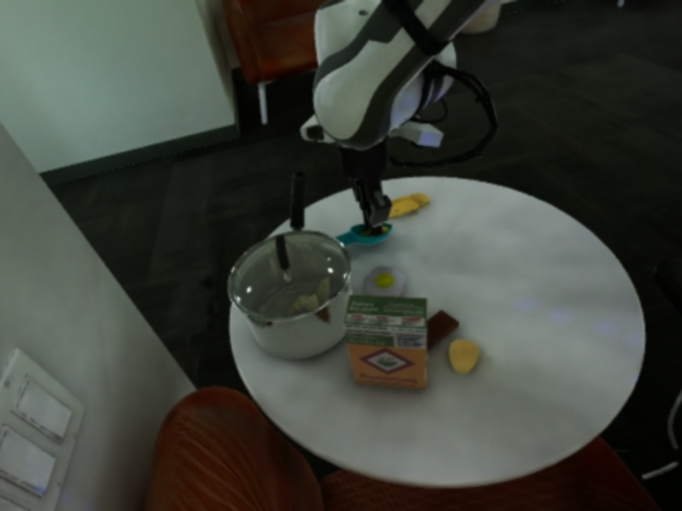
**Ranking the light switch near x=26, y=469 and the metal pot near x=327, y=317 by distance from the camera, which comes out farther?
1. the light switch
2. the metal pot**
2.

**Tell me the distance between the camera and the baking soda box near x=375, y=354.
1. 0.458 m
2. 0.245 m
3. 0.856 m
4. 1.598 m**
1.

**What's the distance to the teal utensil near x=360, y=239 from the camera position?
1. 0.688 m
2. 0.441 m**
1.

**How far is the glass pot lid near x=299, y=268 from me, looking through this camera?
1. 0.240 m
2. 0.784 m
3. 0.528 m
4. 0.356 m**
3.

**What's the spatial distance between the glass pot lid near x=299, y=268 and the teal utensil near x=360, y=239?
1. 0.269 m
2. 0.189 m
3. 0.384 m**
2.

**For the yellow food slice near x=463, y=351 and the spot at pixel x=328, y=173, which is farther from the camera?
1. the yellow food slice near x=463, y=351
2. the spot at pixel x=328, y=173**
2.

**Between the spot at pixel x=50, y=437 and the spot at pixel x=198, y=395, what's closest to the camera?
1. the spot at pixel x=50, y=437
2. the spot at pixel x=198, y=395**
1.

